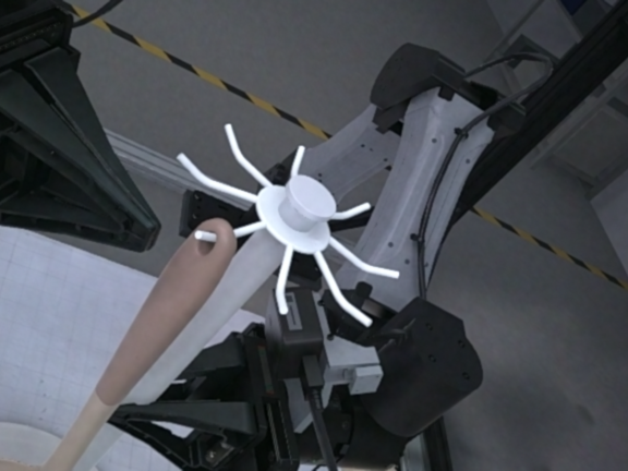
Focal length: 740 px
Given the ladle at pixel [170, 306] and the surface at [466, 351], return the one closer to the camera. It's the ladle at pixel [170, 306].
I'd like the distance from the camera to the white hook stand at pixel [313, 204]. Roughly 323 millimeters from the viewpoint.
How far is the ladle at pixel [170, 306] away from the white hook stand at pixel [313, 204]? Straight line: 76 millimeters.
